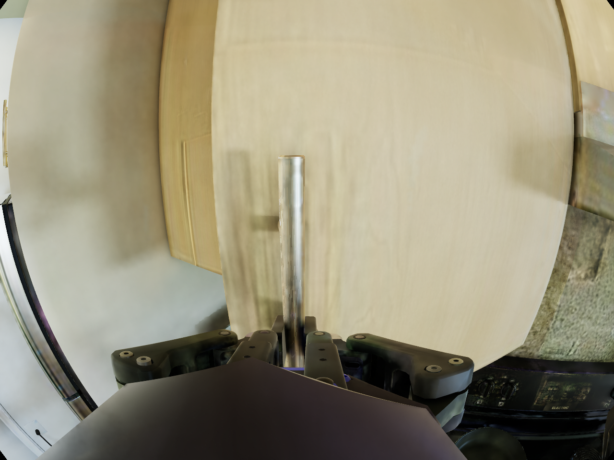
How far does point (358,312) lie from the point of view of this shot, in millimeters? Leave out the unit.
182
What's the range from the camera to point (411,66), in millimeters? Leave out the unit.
138
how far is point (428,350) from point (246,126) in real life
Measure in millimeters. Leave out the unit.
138
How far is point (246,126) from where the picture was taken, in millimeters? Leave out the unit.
131
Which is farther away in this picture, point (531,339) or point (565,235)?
point (531,339)
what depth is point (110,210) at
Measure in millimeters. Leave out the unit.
471
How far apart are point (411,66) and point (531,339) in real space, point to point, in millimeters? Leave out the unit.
795
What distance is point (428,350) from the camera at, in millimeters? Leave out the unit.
84
